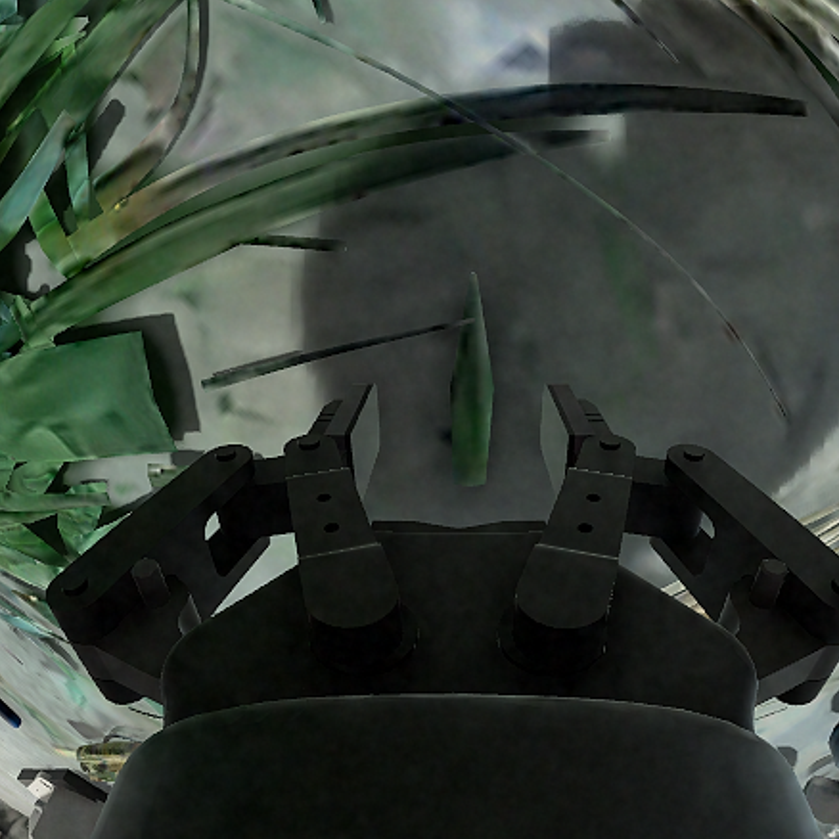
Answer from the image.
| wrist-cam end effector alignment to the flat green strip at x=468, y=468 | right: 0.3cm, down: 3.1cm |
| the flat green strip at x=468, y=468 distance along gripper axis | 2.4cm |
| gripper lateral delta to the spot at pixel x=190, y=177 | left: 9.3cm |
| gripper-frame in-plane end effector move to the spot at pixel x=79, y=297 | left: 14.1cm, up: 3.9cm |
